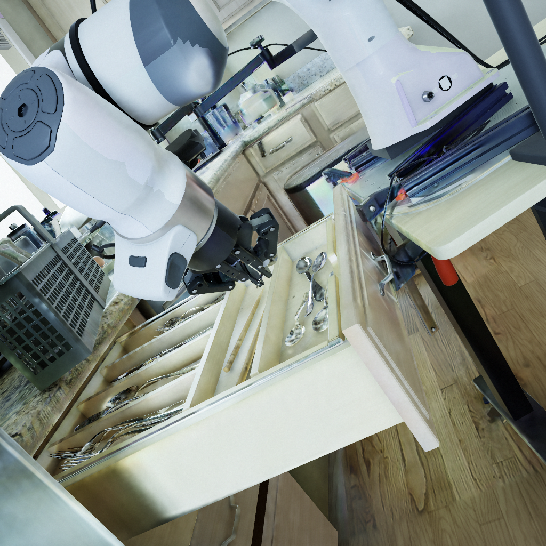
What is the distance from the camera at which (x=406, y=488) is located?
1.36 meters

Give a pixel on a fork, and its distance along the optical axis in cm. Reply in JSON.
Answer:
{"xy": [169, 412], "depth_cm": 63.6}

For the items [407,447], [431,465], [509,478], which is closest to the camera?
[509,478]

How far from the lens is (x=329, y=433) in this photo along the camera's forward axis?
516 millimetres

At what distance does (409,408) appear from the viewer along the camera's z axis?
466 millimetres

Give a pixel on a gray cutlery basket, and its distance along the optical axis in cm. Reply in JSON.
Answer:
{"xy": [80, 294], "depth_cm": 81.5}

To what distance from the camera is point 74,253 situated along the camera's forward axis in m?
0.97

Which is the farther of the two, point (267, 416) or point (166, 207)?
point (267, 416)

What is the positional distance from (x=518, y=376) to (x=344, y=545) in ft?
2.25

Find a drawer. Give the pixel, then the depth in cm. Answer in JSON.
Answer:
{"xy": [280, 143], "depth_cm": 243.4}

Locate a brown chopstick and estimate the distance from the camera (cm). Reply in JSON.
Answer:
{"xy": [243, 334], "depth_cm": 71.5}

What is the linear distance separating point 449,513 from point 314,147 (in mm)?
1733

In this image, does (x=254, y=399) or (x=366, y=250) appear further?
(x=366, y=250)

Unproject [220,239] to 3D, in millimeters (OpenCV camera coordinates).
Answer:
(-52, -33, 490)

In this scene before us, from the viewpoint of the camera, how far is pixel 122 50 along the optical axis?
1.253 ft

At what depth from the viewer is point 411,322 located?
200.0cm

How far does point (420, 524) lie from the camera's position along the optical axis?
49.02 inches

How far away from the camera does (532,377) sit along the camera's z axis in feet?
4.65

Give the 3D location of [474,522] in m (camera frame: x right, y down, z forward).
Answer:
(0.472, 0.584, 1.169)

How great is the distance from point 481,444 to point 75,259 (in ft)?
3.67

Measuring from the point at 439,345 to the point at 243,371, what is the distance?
4.371 ft
